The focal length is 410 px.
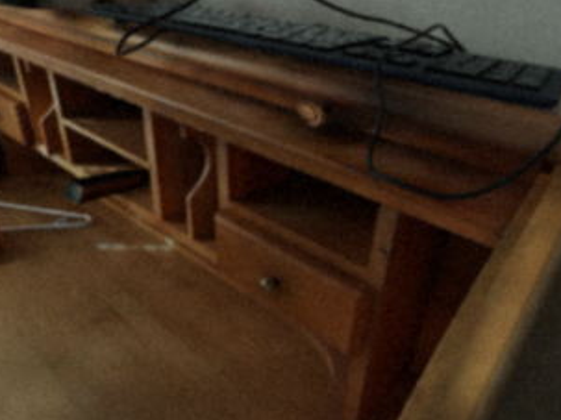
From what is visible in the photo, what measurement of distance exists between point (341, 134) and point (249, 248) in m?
0.198

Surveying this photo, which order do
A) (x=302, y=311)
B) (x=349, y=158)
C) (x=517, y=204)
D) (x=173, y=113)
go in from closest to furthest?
1. (x=517, y=204)
2. (x=349, y=158)
3. (x=173, y=113)
4. (x=302, y=311)

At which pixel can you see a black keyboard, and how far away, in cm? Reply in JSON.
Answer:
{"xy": [306, 43], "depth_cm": 32.0}

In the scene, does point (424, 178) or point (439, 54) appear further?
point (439, 54)

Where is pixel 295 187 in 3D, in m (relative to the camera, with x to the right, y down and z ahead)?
(0.022, -0.028, 0.521)

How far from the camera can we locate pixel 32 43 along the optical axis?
0.595m

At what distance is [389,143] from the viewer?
0.280 meters

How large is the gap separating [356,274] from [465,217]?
0.172 m

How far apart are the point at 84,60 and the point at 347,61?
0.359 meters

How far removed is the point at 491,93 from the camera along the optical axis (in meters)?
0.224

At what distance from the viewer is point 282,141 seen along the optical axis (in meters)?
0.306

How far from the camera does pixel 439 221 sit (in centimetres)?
23.2

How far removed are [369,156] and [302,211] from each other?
0.224m

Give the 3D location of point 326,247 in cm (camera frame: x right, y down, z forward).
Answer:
(4.7, 3.7, 39.9)

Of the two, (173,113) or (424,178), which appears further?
(173,113)

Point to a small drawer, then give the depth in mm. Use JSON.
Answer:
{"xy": [13, 117], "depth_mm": 850}

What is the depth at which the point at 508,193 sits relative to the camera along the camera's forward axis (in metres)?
0.219

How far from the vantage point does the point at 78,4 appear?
20.03 inches

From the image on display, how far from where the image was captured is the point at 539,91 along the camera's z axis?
0.226 m

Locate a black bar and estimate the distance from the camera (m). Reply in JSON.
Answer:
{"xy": [117, 182], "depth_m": 0.680}
